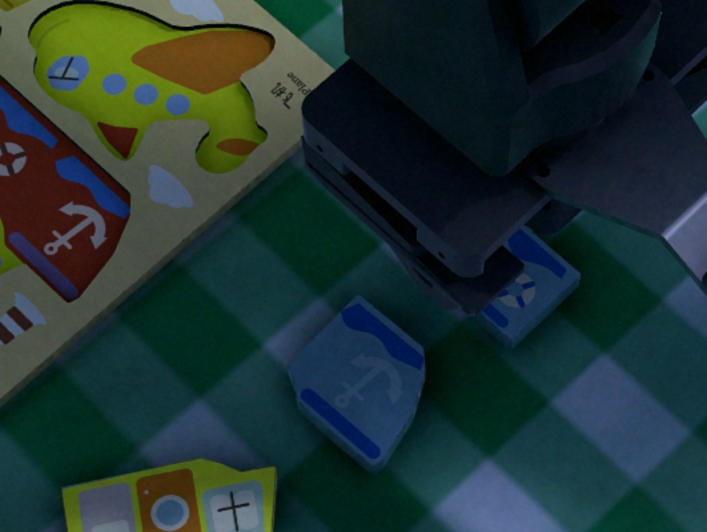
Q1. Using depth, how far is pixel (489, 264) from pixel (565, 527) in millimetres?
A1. 106 mm.

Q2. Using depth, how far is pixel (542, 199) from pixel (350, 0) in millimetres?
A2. 74 mm.

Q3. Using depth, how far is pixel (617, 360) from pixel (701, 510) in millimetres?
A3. 54 mm.

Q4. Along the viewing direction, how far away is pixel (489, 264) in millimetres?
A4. 558 mm.

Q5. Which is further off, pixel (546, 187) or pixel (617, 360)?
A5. Pixel (617, 360).

